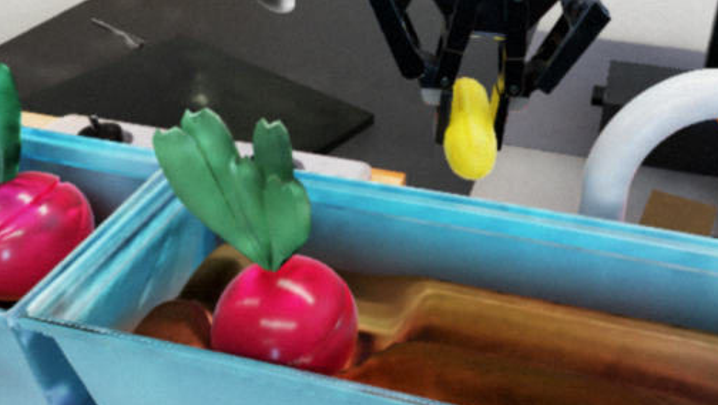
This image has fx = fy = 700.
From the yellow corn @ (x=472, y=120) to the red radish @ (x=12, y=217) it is 22.9 centimetres.
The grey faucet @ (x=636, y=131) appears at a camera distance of 25.7 centimetres.
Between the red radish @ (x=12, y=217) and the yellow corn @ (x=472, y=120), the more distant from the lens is the yellow corn.
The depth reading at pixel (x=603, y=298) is 27.7 centimetres.
